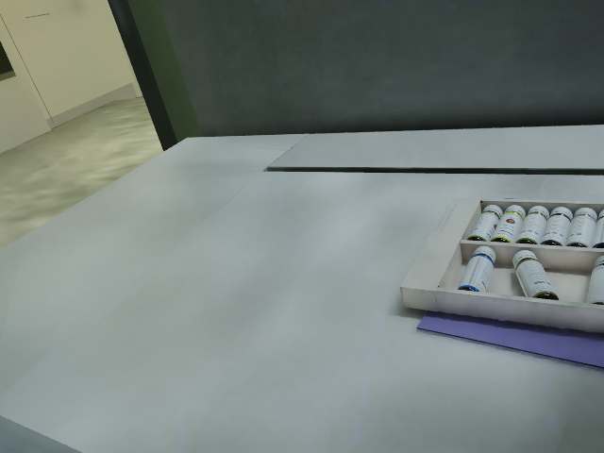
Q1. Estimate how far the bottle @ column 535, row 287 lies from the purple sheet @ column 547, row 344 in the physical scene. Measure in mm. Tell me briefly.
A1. The distance is about 53 mm.

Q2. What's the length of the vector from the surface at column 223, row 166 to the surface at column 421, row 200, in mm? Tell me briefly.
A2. approx 436 mm

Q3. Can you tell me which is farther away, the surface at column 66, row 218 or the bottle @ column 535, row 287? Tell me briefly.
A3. Looks like the surface at column 66, row 218.

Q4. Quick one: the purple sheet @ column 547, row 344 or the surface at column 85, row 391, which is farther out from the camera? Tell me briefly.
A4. The surface at column 85, row 391 is the farther one.

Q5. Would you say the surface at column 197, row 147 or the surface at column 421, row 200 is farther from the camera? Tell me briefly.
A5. It would be the surface at column 197, row 147.

